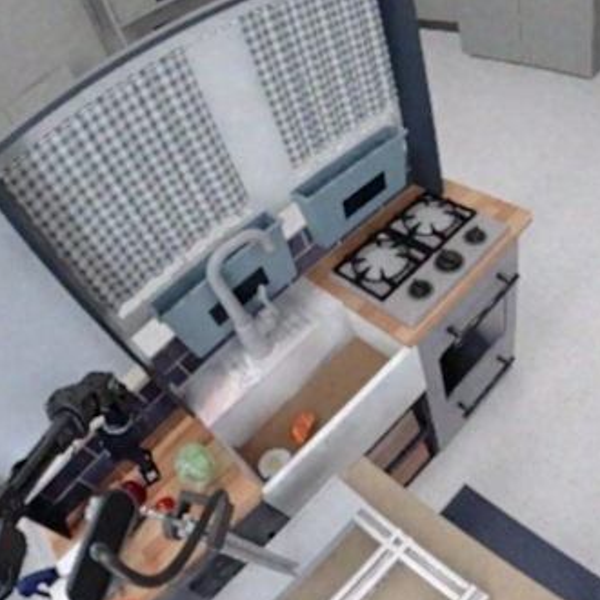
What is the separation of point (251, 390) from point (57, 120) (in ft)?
1.683

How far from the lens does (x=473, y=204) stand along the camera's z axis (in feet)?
2.862

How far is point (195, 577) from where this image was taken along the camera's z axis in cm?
63.5

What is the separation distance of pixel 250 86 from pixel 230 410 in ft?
1.687

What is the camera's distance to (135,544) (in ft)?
2.093

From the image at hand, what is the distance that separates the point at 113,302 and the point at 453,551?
0.582 metres

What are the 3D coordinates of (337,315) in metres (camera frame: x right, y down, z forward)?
(0.067, 0.028, 0.823)

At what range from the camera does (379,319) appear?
0.763 meters

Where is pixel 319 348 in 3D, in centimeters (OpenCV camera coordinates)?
(3.4, 8.7, 83.2)

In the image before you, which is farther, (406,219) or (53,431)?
(406,219)

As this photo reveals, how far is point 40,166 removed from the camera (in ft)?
1.643

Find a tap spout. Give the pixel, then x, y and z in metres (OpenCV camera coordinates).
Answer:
[215, 270], at (-0.125, -0.044, 0.668)

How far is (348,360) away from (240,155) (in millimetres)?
418

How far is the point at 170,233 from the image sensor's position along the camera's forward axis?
66.3 centimetres

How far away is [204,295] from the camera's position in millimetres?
709

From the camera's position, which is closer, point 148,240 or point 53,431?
point 53,431

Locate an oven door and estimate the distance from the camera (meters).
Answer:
[471,328], 0.751 meters

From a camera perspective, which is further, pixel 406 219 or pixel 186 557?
pixel 406 219

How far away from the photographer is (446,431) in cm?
101.4
